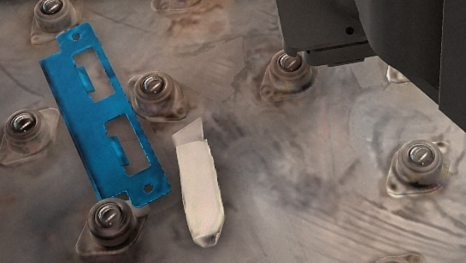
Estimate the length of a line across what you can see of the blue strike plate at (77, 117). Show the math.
Actual size ≈ 3.9 cm
Edges: (70, 135), (130, 105)
Size in the image = √((130 − 70)² + (135 − 105)²) = 67 px
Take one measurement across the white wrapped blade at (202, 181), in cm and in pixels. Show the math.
Actual size ≈ 2.1 cm
Edges: (181, 186), (218, 179)
Size in the image = √((218 − 181)² + (186 − 179)²) = 38 px
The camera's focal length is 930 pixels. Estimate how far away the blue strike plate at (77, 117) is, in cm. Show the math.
Distance = focal length × actual size ÷ size in the image = 930 × 3.9 ÷ 67 = 54.1 cm
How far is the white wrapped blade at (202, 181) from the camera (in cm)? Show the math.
Distance = focal length × actual size ÷ size in the image = 930 × 2.1 ÷ 38 = 51.4 cm
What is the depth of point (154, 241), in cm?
51.3
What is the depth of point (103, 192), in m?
0.531
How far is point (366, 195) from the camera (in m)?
0.521
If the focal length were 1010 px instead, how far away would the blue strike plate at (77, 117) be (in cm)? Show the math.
Distance = focal length × actual size ÷ size in the image = 1010 × 3.9 ÷ 67 = 58.8 cm
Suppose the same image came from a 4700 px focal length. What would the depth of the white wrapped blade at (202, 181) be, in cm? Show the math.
Distance = focal length × actual size ÷ size in the image = 4700 × 2.1 ÷ 38 = 259.7 cm
